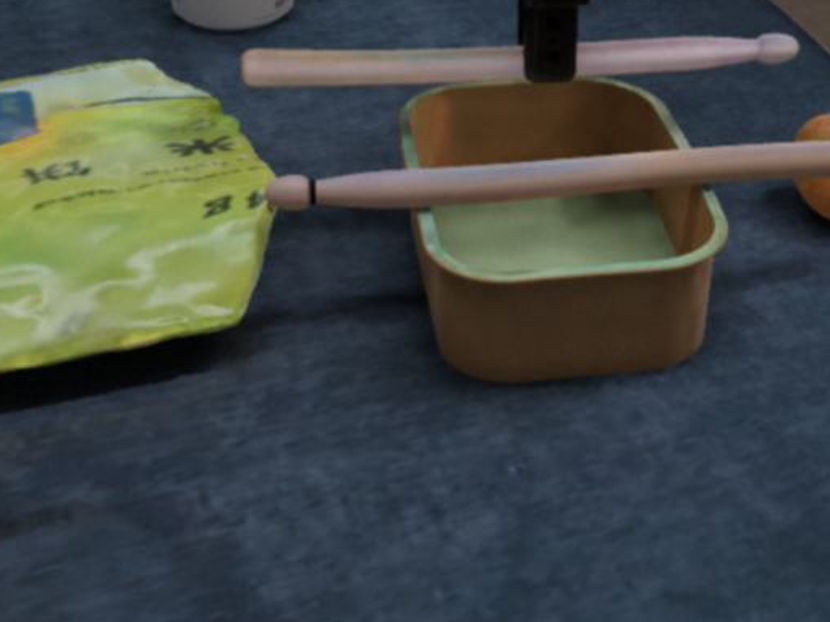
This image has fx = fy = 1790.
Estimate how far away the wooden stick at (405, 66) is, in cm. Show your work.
Physical span ≈ 11.8 cm
Opposite edges: (241, 68), (524, 65)
Apparent span = √((524 − 241)² + (68 − 65)²) = 283 px
Depth = focal length × physical span / apparent span = 1790 × 11.8 / 283 = 74.6 cm
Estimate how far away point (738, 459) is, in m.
0.669
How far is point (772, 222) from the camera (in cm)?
82.6
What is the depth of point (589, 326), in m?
0.699
